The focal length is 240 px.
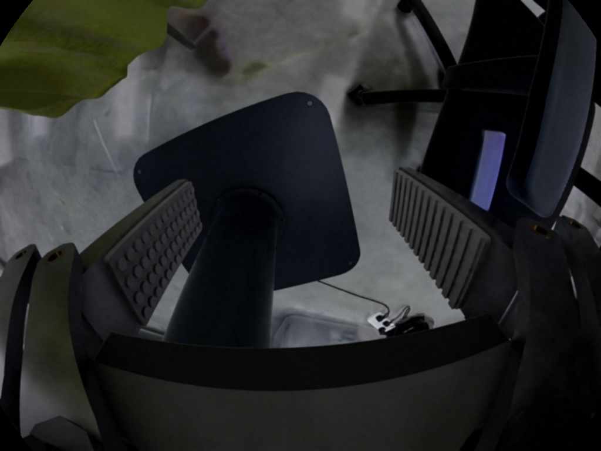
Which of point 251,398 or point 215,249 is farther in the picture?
point 215,249

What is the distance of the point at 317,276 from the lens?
2.370 feet

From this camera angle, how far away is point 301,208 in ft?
1.967

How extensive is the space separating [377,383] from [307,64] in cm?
79.1

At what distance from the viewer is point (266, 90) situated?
0.663 meters

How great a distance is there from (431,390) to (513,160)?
0.210m

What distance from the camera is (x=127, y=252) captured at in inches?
1.80

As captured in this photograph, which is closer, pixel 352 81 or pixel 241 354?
pixel 241 354

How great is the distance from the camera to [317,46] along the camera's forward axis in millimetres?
594

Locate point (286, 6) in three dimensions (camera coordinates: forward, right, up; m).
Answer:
(0.519, -0.044, 0.664)

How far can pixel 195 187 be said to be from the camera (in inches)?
21.82

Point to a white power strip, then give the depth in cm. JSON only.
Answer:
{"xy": [384, 325], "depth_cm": 121.6}

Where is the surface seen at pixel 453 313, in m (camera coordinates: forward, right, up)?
(1.337, 1.045, -0.597)

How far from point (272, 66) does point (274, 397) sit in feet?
2.596

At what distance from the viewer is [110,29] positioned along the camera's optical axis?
136 millimetres

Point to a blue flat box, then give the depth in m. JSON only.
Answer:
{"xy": [480, 184], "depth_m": 0.326}

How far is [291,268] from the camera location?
700mm

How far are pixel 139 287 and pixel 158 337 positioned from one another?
1765 millimetres

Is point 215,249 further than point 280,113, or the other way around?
point 280,113
